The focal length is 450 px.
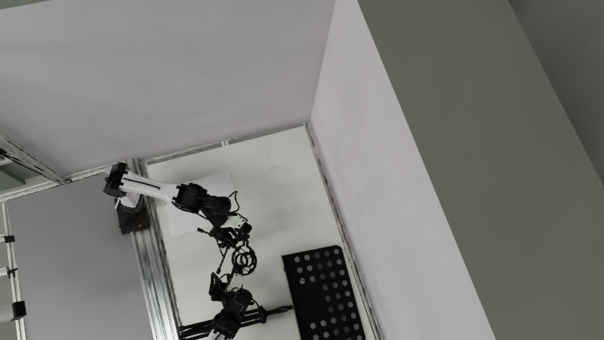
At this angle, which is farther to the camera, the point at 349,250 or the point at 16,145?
the point at 349,250

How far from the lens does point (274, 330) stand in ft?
5.665

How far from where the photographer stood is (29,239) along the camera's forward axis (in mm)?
1771

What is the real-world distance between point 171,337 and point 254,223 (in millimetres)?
542

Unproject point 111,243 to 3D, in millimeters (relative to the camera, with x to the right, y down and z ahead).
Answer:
(-770, 297, 1790)

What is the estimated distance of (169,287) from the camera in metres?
1.767

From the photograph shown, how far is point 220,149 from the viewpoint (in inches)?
76.87

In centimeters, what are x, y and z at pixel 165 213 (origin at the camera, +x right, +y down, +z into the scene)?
(-56.7, 18.2, 184.4)

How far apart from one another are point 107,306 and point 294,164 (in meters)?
0.942

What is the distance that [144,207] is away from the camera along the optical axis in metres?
1.815

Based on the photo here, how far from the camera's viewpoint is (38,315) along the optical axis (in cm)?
168.1

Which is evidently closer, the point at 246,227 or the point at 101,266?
the point at 246,227

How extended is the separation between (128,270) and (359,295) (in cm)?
92.6

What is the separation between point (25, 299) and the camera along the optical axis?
169.6cm

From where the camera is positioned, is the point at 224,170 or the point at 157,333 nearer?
the point at 157,333

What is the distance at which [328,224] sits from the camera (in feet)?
6.165

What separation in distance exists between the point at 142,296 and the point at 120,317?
0.111 metres
